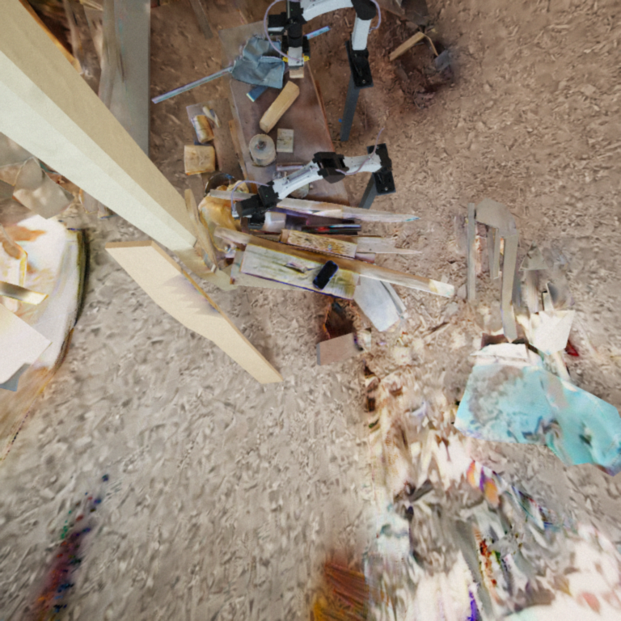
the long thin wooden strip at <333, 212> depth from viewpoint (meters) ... 2.04
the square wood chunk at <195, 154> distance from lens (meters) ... 2.14
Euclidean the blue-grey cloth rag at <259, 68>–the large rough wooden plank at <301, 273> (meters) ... 0.89
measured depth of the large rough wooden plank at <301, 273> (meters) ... 1.95
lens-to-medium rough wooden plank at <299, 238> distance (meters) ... 1.99
